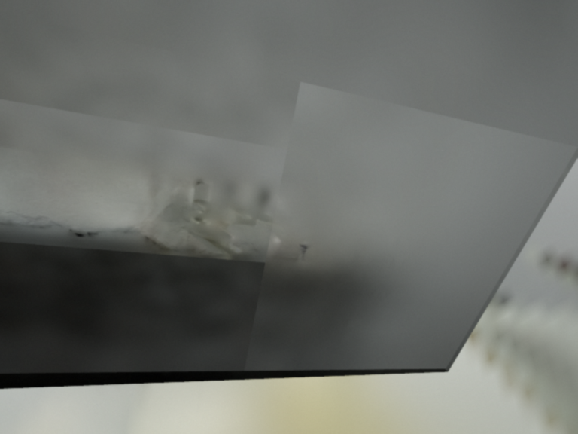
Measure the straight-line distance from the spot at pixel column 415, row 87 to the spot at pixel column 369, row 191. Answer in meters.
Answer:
It comes to 0.430 m.
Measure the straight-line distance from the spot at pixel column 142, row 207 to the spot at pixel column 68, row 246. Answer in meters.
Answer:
It comes to 0.338 m.
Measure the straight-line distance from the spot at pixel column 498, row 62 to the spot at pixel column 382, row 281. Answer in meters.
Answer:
It comes to 1.045 m.
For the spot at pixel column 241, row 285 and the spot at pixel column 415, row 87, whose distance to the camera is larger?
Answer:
The spot at pixel column 241, row 285 is the more distant one.
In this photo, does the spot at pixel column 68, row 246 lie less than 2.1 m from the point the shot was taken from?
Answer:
Yep.
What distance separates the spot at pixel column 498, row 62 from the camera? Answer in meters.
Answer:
Its depth is about 1.056 m.
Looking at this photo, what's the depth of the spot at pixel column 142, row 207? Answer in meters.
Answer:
1.069 m or so.
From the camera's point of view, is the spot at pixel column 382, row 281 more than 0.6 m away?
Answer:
Yep.
